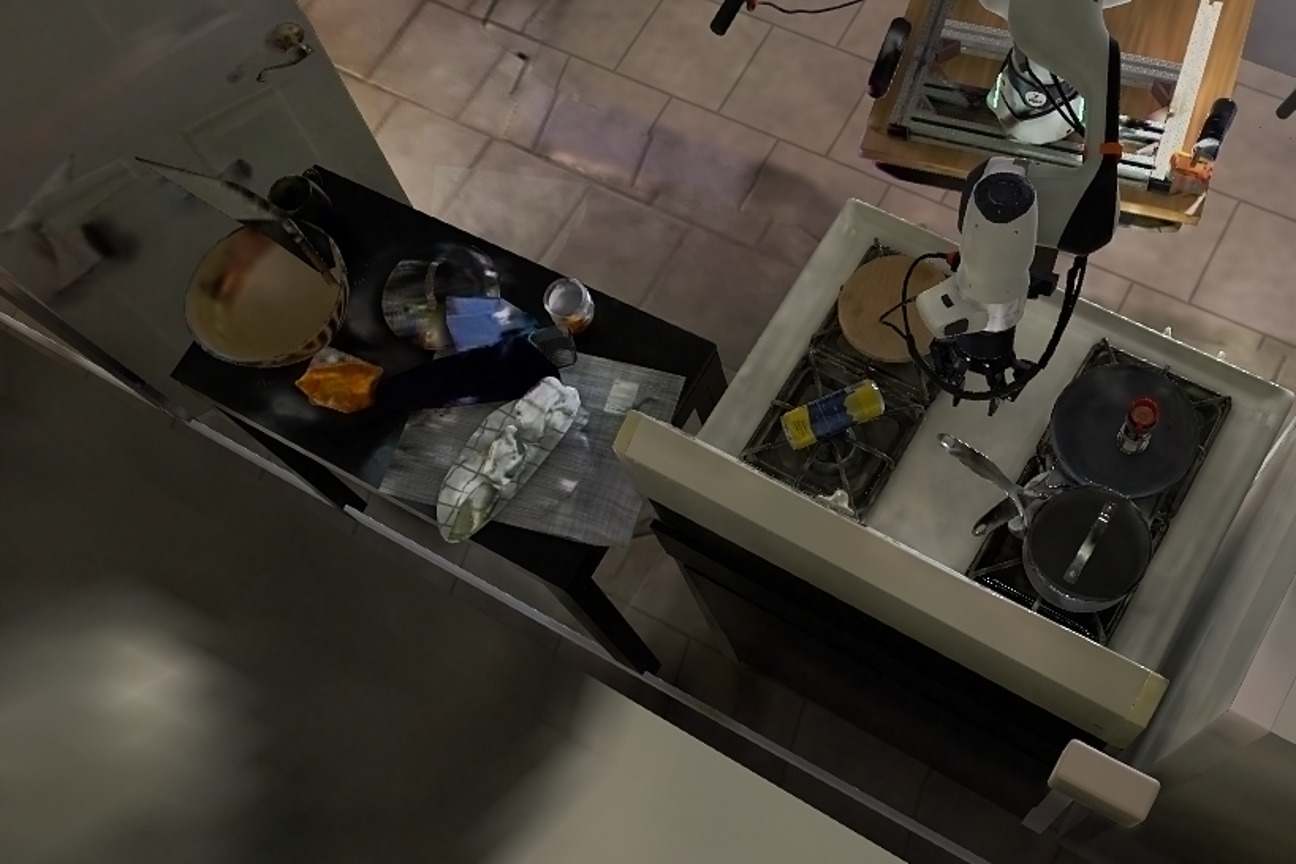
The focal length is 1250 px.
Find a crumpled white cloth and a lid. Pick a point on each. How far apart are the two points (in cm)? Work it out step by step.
Crumpled white cloth: at (459, 518), depth ≈ 206.2 cm
Lid: at (1102, 556), depth ≈ 167.0 cm
Difference in the image plane ≈ 95.1 cm
Depth difference = 206.2 - 167.0 = 39.2 cm
Distance = √(difference in the image plane² + depth difference²) = √(95.1² + 39.2²) = 102.9 cm
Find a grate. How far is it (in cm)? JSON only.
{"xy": [883, 456], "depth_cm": 186.0}
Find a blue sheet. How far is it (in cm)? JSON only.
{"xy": [483, 326], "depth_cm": 220.8}
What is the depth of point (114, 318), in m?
2.666
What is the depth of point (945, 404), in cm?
191.5
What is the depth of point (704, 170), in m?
3.182
